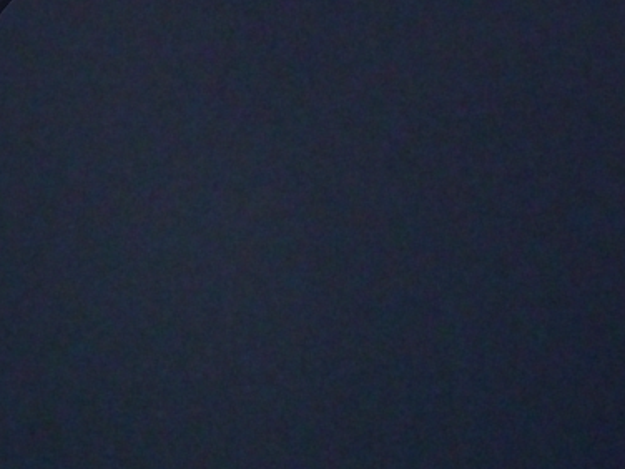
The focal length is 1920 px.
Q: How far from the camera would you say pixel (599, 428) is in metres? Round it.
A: Approximately 0.11 m.
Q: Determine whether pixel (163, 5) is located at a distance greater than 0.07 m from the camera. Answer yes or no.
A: Yes.
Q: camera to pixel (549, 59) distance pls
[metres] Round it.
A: Approximately 0.11 m.
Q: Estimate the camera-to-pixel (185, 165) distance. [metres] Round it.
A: Approximately 0.11 m.
